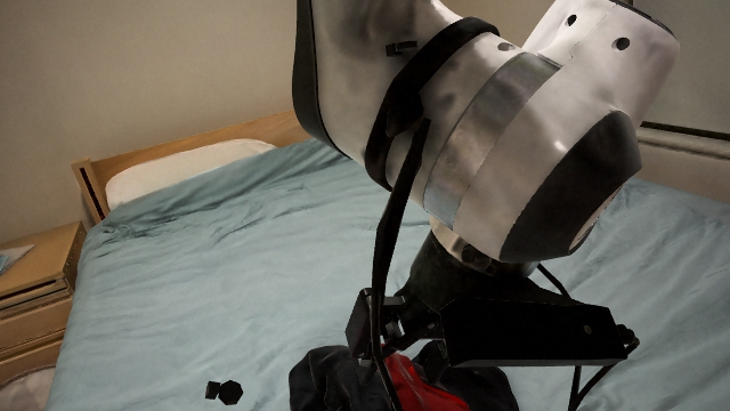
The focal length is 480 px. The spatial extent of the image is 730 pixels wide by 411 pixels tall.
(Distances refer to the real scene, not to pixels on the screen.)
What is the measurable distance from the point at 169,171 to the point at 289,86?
31.45 inches

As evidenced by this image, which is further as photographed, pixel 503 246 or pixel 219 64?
pixel 219 64

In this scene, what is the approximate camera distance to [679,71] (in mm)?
1573

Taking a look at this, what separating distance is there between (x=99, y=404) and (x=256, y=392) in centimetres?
28.4

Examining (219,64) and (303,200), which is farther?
(219,64)

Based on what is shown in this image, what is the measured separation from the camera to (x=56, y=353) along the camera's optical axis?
5.454 ft

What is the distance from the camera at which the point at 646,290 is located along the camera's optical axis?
848mm

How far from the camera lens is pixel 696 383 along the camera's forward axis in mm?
661

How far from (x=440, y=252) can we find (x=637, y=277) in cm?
70.3

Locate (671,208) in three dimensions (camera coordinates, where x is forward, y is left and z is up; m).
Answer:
(1.081, -0.697, -0.006)

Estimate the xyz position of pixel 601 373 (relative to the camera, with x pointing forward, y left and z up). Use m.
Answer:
(0.382, -0.190, -0.135)

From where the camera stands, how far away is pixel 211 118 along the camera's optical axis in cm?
215.3

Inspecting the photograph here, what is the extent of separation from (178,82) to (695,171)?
199.9cm

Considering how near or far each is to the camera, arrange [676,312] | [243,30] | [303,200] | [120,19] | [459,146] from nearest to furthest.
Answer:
[459,146]
[676,312]
[303,200]
[120,19]
[243,30]

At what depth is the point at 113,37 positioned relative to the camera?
190.9 cm

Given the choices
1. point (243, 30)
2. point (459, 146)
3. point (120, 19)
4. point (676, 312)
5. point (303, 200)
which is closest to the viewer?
point (459, 146)

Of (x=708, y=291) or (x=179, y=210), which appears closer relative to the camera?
(x=708, y=291)

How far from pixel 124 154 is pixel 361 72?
1.990 metres

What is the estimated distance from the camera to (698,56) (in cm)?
150.4

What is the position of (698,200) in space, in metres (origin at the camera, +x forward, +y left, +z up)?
(1.087, -0.763, 0.012)

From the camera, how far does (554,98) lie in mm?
201

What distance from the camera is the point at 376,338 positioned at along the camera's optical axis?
0.192 meters

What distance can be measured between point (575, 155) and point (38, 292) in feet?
6.053
